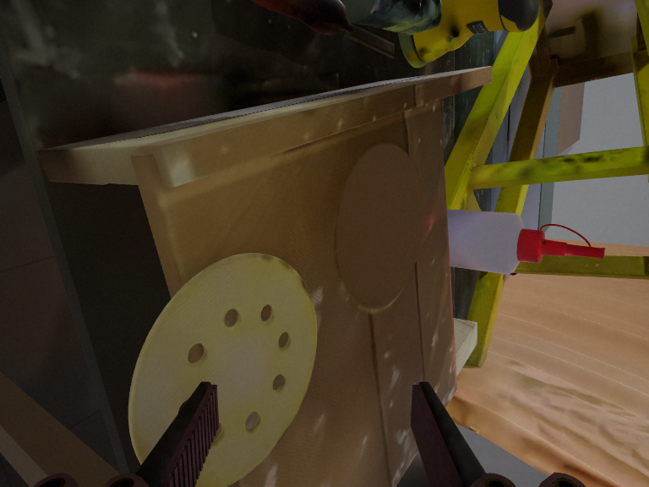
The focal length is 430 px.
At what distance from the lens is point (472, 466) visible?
128mm

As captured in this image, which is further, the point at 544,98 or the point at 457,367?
the point at 544,98

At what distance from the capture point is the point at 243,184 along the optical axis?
208mm

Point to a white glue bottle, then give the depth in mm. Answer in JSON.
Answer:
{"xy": [493, 238], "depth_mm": 401}

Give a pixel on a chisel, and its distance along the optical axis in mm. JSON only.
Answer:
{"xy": [324, 13], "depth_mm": 376}

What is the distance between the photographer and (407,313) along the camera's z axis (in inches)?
14.43

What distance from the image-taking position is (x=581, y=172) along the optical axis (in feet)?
1.84

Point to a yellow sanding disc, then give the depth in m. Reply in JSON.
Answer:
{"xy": [256, 355], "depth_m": 0.220}

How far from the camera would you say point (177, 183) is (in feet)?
0.56

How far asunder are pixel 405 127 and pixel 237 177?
0.17m

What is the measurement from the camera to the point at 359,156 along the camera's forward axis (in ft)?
0.93

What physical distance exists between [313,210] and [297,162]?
0.100ft

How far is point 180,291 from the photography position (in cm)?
17.9

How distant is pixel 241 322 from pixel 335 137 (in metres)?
0.13

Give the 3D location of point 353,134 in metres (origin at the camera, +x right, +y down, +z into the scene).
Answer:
(0.019, -0.071, 0.276)

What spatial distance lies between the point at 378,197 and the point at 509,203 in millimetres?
687

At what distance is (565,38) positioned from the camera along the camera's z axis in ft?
3.07

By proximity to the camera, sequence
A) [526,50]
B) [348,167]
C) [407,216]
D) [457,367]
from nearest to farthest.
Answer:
[348,167] < [407,216] < [457,367] < [526,50]

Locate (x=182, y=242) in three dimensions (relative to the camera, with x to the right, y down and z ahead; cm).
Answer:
(-6.1, -0.1, 18.5)

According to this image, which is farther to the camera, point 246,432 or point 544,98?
point 544,98
